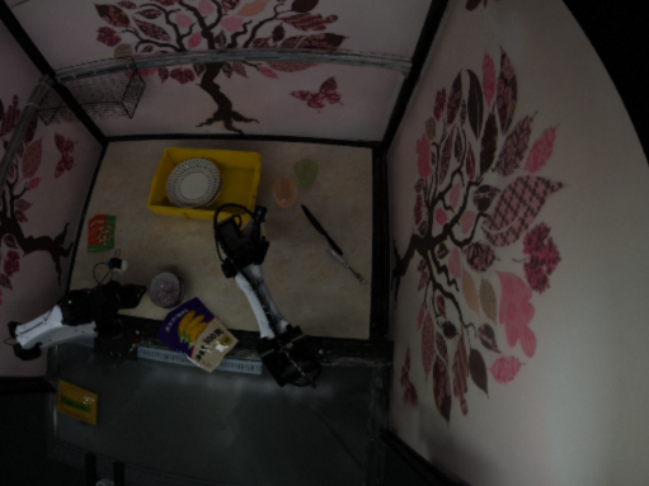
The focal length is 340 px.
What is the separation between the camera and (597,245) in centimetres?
26.5

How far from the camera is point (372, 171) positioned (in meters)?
1.282

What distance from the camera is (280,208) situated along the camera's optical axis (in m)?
1.162

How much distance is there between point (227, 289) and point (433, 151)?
2.441 ft

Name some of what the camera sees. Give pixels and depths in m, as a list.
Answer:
- yellow food packet (71, 406): 0.860 m
- translucent green cup (305, 171): 1.194 m
- translucent orange cup (282, 189): 1.161 m
- yellow-rimmed plate (200, 175): 1.140 m
- striped bowl (169, 283): 1.014 m

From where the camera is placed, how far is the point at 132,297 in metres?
0.832

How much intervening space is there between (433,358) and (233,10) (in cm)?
98.4

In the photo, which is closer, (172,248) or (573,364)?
(573,364)

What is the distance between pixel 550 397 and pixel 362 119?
3.627 ft

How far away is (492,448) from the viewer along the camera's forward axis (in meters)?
0.412

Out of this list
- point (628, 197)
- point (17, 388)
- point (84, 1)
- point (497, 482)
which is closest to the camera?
point (628, 197)

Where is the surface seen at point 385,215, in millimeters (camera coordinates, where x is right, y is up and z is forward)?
(224, 103, 1240)

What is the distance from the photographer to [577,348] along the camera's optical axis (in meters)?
0.283

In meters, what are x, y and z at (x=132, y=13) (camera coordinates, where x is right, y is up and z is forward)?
(-0.514, 0.638, 0.683)

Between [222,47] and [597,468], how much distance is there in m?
1.177

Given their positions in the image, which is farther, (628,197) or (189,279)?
(189,279)

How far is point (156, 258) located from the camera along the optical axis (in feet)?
3.544

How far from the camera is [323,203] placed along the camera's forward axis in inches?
46.37
